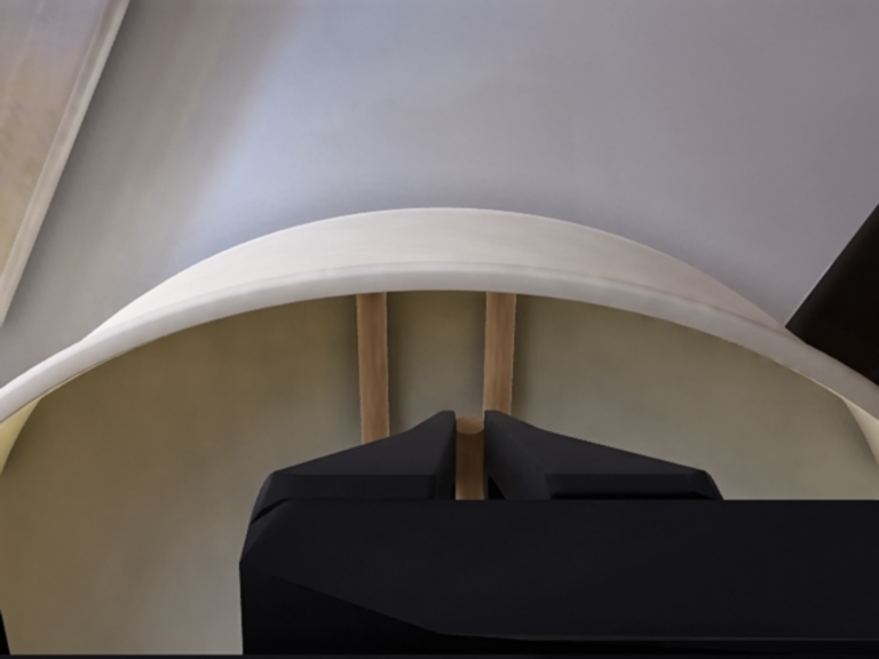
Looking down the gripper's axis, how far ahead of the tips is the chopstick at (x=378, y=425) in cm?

~5.3 cm

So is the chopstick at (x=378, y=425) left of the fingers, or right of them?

left

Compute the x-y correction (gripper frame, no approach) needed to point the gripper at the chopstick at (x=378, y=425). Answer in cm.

2.1 cm to the left / 2.4 cm down

